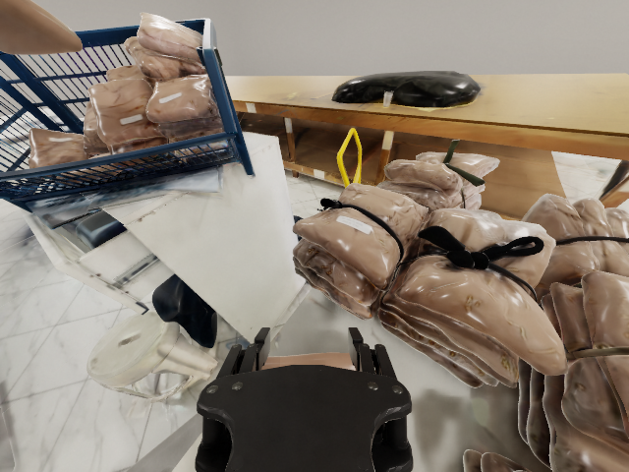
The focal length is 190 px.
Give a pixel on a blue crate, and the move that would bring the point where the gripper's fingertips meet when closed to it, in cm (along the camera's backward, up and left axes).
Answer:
(224, 96), offset (-20.8, 34.8, 16.8)

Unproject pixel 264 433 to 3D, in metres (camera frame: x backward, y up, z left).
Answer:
(-0.062, -0.065, 0.016)

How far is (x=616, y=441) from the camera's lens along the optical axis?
0.134 meters

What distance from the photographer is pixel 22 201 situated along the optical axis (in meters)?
0.446

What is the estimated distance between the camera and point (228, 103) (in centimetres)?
36.8

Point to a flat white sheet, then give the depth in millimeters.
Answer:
(130, 195), 439 millimeters

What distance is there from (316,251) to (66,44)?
1.394 feet

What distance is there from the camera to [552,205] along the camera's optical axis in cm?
29.3

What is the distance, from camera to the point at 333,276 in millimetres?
228

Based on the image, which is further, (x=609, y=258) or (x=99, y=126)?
(x=99, y=126)

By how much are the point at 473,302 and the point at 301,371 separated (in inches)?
6.63

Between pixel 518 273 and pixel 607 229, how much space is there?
0.642 ft

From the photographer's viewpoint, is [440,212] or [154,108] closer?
[440,212]

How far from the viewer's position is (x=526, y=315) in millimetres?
162

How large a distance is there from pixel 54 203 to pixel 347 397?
2.498 feet

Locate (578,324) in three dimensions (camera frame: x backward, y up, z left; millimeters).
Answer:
(-186, -88, -261)

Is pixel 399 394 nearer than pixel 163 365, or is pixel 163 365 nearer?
pixel 399 394

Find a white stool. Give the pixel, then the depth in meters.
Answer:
(124, 357), 0.759 meters

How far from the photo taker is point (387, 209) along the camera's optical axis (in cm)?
25.2

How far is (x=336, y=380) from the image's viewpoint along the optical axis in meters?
0.087
